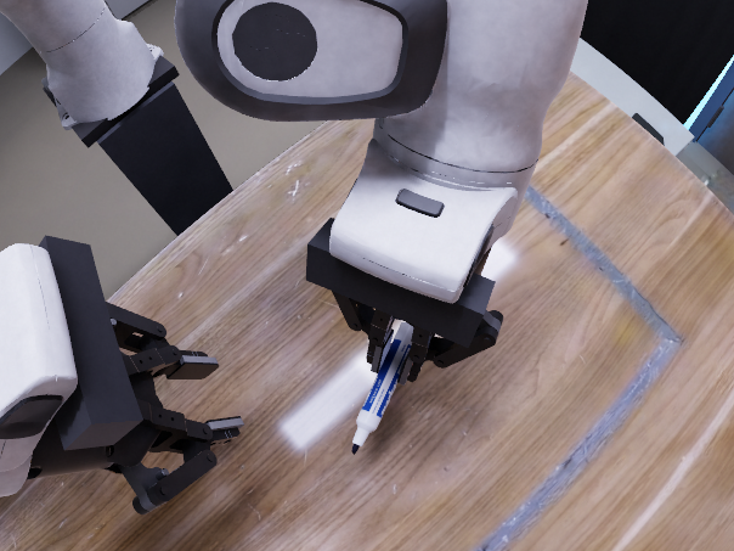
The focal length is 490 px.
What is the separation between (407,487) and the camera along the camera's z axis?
411mm

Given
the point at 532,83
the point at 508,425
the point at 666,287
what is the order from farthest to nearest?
the point at 666,287 > the point at 508,425 > the point at 532,83

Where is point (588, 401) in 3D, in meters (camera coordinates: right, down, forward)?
(0.220, 0.117, 0.433)

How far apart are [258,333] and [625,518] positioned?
0.413 m

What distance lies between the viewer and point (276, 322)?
48.1 centimetres

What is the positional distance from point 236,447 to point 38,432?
0.301 metres

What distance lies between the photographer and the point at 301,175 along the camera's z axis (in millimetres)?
551

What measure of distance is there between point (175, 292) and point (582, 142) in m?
0.513

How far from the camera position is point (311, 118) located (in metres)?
0.203

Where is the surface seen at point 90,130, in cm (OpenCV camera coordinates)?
(-38.3, -21.9, 59.4)

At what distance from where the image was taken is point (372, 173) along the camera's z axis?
228mm

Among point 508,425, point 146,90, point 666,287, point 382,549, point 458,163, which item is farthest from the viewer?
point 146,90

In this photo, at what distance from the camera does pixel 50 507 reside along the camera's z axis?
1.349 ft

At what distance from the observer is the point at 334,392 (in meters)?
0.450

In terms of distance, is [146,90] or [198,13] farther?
[146,90]

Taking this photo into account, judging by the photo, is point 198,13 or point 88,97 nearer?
point 198,13

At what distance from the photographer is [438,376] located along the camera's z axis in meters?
0.451

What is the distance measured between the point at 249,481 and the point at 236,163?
1.404 metres

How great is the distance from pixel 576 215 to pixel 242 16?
0.451 meters

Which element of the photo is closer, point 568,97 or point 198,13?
point 198,13

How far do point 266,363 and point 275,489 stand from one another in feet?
0.407

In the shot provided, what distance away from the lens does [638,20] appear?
1.406 metres

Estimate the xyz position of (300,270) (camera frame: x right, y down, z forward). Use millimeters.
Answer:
(-69, -5, 503)
